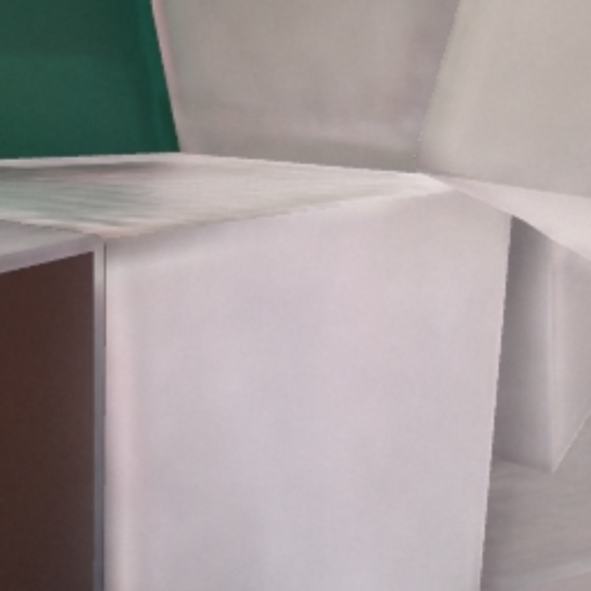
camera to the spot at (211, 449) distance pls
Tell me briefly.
Looks like 4.4 in.
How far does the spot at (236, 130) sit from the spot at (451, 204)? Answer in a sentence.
It comes to 2.2 in.
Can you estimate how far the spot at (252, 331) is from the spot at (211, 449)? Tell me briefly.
Close to 0.5 in.
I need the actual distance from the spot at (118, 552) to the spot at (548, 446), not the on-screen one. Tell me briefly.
~5.0 in
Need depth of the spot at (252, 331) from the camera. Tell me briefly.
About 4.6 in.
